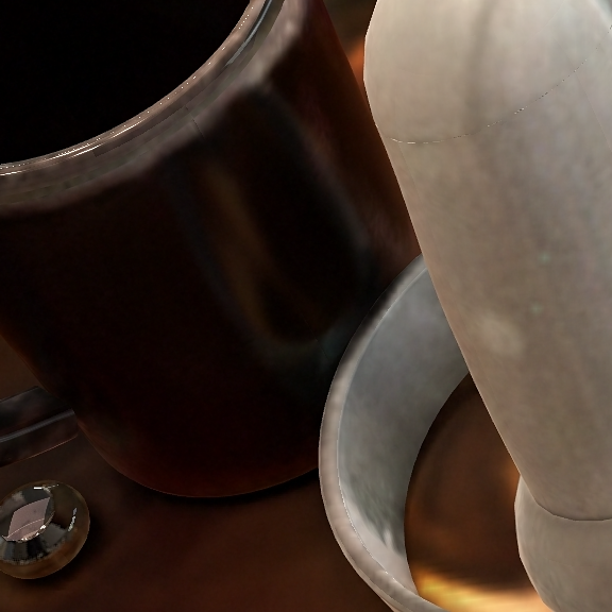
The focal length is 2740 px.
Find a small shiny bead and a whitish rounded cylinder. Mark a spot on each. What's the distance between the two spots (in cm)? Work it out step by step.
Small shiny bead: at (43, 516), depth ≈ 46.0 cm
Whitish rounded cylinder: at (573, 264), depth ≈ 35.0 cm
Difference in the image plane ≈ 9.7 cm
Depth difference = 46.0 - 35.0 = 11.0 cm
Total distance = sqrt(difference in the image plane^2 + depth difference^2) = sqrt(9.7^2 + 11.0^2) = 14.7 cm
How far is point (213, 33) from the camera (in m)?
0.467
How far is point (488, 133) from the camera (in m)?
0.338
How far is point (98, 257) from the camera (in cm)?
40.9
